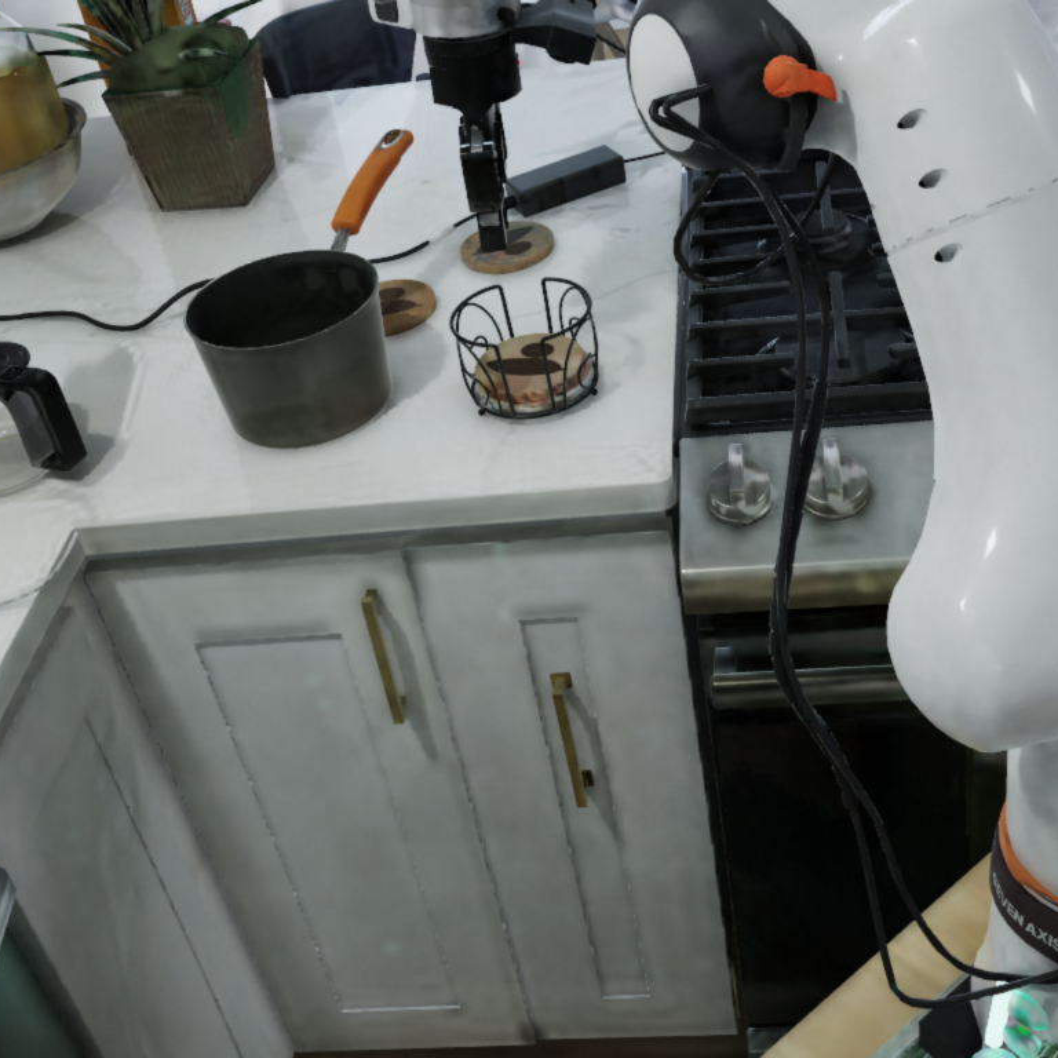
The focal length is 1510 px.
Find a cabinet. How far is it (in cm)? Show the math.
Pixel: (575, 723)
Endpoints: (469, 798), (703, 767)
Size in the image = √((703 − 469)² + (798 − 767)²) = 236 px
Physical size ≈ 23.3 cm
Distance from the camera = focal length × physical size ÷ size in the image = 1510 × 23.3 ÷ 236 = 149.1 cm
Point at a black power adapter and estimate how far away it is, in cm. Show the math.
Pixel: (555, 186)
Endpoints: (515, 198), (623, 160)
Size in the image = √((623 − 515)² + (198 − 160)²) = 114 px
Physical size ≈ 12.8 cm
Distance from the camera = focal length × physical size ÷ size in the image = 1510 × 12.8 ÷ 114 = 169.5 cm
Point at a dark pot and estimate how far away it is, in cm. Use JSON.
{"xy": [269, 371], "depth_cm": 125.6}
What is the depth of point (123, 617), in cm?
135.0
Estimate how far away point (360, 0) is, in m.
2.075
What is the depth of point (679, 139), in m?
0.766
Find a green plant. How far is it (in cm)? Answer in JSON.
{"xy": [196, 139], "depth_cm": 168.2}
